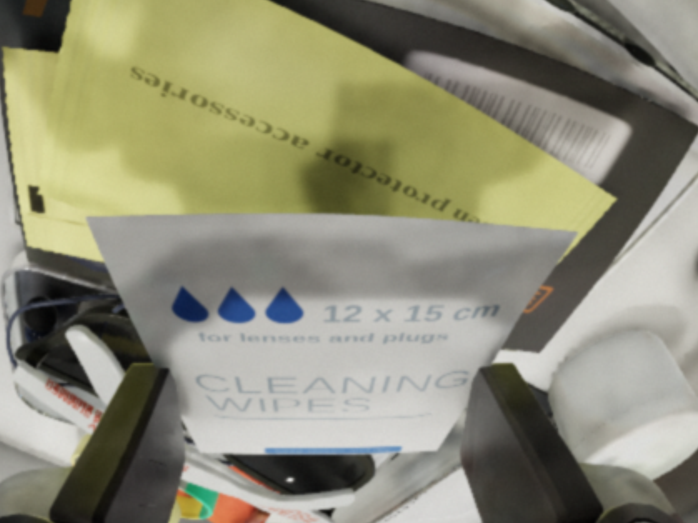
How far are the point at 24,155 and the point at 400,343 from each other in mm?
91

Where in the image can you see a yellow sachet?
[50,230]

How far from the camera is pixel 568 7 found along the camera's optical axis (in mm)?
92

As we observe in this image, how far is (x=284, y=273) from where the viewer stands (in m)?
0.060

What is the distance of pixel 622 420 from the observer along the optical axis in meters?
0.150

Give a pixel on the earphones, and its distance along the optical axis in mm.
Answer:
(35,328), 142 mm

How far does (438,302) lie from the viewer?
65 millimetres

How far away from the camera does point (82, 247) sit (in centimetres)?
12.0

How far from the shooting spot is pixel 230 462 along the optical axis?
189 mm

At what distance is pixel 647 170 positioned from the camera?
0.378 ft

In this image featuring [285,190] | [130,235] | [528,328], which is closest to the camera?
[130,235]

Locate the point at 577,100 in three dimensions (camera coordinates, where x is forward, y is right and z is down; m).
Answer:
(0.102, 0.050, -0.035)

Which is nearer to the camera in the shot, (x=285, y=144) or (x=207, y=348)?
(x=207, y=348)

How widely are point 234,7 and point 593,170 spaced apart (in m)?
0.089

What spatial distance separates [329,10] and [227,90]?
0.025m

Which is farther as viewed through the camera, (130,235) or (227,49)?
(227,49)

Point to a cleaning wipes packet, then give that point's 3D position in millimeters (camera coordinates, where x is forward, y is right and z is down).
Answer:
(300, 328), at (69, -6, 9)

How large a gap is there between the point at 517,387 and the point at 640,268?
0.368 ft

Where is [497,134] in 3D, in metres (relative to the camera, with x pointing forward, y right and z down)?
(0.103, 0.031, -0.026)

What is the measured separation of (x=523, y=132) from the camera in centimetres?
10.8
